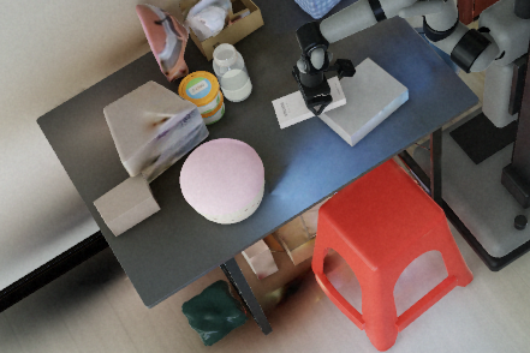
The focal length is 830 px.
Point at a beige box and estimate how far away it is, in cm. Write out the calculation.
Position in the image: (140, 207)
Opposite edges: (103, 219), (151, 189)
Span in the image = sqrt((151 - 103)^2 + (219 - 189)^2) = 57 px
True span: about 14.0 cm
Distance from the camera = focal length * true span / span in the image = 830 * 14.0 / 57 = 203.9 cm
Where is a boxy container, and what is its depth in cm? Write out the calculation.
Position in the image: (143, 136)
Opposite edges: (117, 150), (195, 105)
Span in the image = sqrt((195 - 117)^2 + (150 - 105)^2) = 90 px
True span: about 22.5 cm
Distance from the camera = focal length * true span / span in the image = 830 * 22.5 / 90 = 207.5 cm
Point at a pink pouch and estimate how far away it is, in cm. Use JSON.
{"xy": [171, 37], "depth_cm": 215.2}
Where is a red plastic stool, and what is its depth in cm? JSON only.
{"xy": [363, 214], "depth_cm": 234.6}
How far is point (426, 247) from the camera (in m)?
2.366
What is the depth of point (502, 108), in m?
2.303
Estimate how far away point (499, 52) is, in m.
2.087
